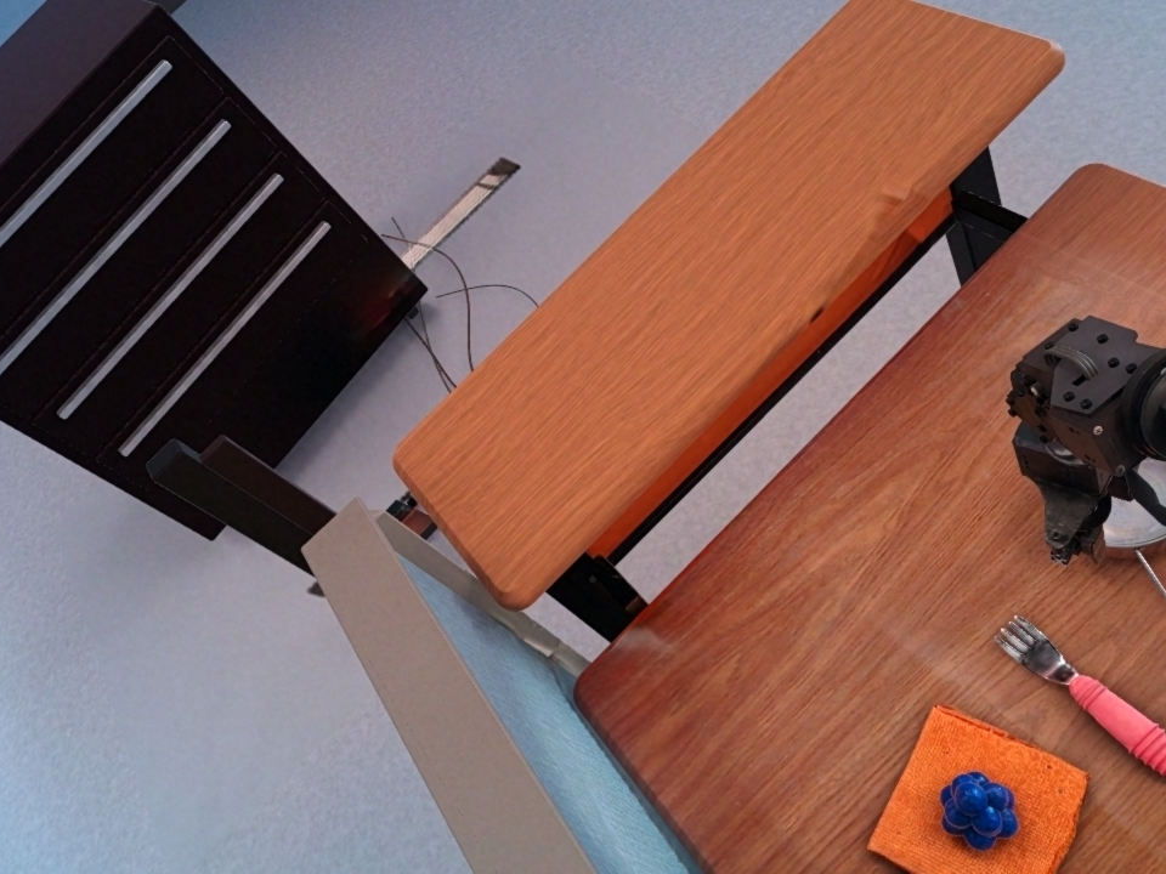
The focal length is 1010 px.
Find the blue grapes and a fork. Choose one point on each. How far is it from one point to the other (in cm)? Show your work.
Blue grapes: at (968, 795), depth ≈ 61.1 cm
Fork: at (1148, 743), depth ≈ 60.9 cm
Difference across the image ≈ 11.2 cm
Depth difference = 61.1 - 60.9 = 0.2 cm
Distance = sqrt(difference across the image^2 + depth difference^2) = sqrt(11.2^2 + 0.2^2) = 11.2 cm
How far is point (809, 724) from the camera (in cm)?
72.3
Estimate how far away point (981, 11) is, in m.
1.922
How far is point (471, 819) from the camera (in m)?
0.551
